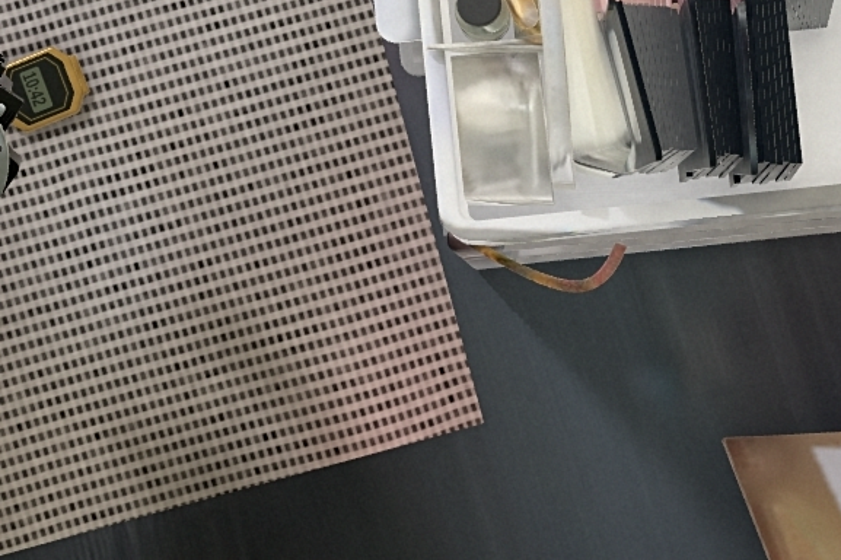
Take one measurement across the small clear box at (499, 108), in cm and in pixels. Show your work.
Physical span ≈ 5.7 cm
Endpoints: (494, 52), (509, 205)
Apparent span = √((509 − 494)² + (205 − 52)²) = 154 px
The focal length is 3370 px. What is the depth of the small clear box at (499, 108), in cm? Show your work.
Depth = focal length × physical span ÷ apparent span = 3370 × 5.7 ÷ 154 = 124.7 cm
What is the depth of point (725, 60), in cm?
118.2
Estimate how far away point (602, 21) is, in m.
1.214
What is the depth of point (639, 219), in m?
1.246
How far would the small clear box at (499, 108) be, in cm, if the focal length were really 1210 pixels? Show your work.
Depth = focal length × physical span ÷ apparent span = 1210 × 5.7 ÷ 154 = 44.8 cm
